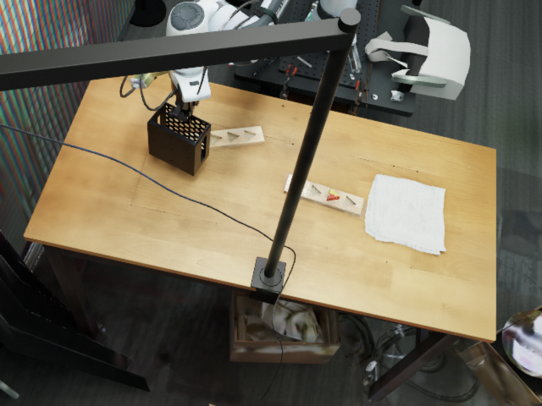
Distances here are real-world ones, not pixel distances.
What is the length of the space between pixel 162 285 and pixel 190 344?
0.26 m

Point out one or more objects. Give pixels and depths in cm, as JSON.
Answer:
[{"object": "white headset", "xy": [436, 57], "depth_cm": 197.9}, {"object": "black holder", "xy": [187, 158], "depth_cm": 154.9}, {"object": "bare wooden block", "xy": [236, 134], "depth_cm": 172.2}, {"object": "white towel", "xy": [422, 217], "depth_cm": 167.9}]

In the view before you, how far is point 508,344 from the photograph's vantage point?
2.23 meters

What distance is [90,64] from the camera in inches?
28.60

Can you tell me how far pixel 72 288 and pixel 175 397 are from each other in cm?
66.0

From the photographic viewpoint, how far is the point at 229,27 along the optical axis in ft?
4.26

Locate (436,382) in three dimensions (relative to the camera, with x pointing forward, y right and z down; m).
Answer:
(2.362, 0.630, 0.685)

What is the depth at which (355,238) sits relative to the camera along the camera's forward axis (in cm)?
162.9

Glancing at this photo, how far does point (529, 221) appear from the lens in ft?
9.14

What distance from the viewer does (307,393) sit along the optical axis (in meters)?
2.27

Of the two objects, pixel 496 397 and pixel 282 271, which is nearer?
pixel 282 271

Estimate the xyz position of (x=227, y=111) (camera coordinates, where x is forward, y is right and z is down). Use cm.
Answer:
(177.4, -12.5, -26.3)

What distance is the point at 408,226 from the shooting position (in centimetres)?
166.2

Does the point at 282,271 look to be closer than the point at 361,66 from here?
Yes

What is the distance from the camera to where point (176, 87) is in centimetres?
137.8

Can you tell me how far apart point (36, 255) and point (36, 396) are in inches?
20.64

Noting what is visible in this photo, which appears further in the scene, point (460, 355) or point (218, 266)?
point (460, 355)

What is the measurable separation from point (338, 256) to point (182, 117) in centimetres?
52.8
